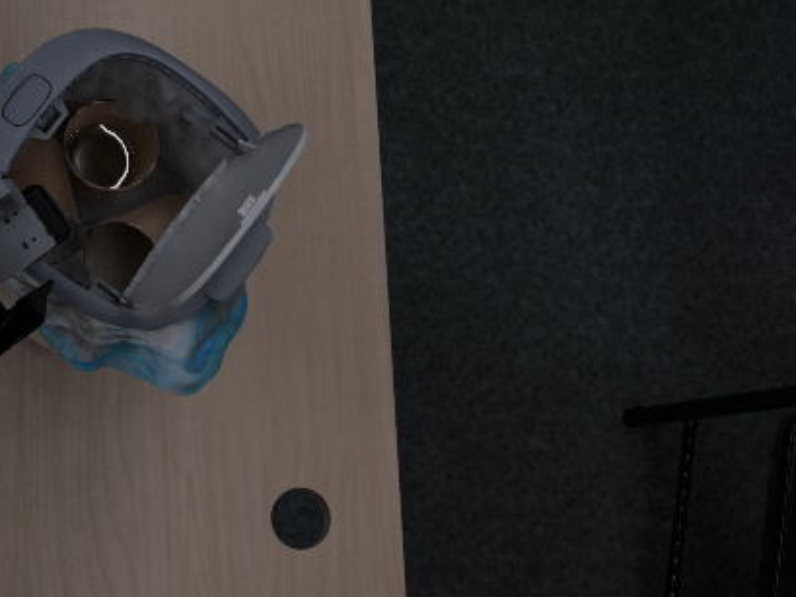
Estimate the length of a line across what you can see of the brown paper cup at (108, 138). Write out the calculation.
Real size ≈ 7.2 cm
Edge pixels: (99, 100), (121, 190)
Size in the image = √((121 - 99)² + (190 - 100)²) = 93 px
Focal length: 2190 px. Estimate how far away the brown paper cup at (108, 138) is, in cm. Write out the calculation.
Distance = focal length · real size / size in the image = 2190 · 7.2 / 93 = 169.5 cm
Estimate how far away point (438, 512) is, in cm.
248.0
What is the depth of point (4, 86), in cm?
154.5
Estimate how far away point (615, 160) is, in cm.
263.5
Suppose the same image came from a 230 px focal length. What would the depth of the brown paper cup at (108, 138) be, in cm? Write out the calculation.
Distance = focal length · real size / size in the image = 230 · 7.2 / 93 = 17.8 cm
